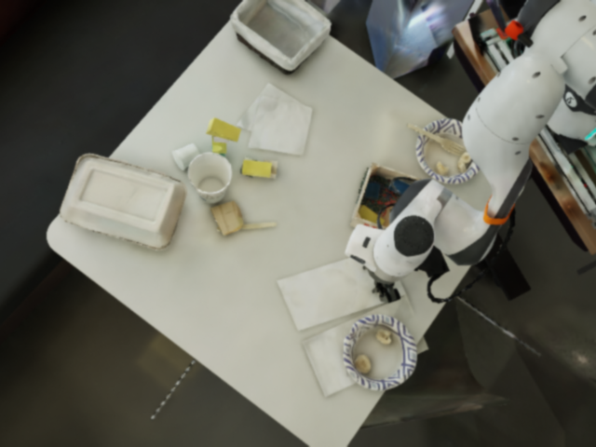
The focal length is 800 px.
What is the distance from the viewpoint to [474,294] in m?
2.45

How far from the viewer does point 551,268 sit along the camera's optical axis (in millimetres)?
2493

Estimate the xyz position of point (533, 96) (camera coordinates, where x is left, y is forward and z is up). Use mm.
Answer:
(-340, 1155, 184)

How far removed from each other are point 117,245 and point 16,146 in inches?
19.82

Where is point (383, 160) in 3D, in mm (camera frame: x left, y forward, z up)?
(-188, 1766, 139)

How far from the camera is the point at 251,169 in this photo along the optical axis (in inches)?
66.43

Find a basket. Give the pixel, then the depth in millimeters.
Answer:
[277,41], 1812 millimeters

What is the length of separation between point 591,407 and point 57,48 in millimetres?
1833

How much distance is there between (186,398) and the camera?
7.586ft

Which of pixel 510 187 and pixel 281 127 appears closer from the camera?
pixel 510 187

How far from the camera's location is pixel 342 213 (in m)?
1.73

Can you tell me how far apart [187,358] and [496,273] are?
94.2 cm

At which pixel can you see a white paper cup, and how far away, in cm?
[202,178], 171.0 cm

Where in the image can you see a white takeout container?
(155, 199)

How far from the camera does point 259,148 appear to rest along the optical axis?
68.76 inches

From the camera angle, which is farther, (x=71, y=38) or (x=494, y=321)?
(x=494, y=321)

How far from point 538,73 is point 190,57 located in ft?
3.71

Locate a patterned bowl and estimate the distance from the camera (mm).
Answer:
[401,345], 1648 mm

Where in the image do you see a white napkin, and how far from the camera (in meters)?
(278, 110), 1.774 meters

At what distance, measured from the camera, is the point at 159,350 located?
92.16 inches

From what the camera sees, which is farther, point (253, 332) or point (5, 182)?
point (5, 182)

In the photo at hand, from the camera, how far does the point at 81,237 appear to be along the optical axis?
1665 millimetres
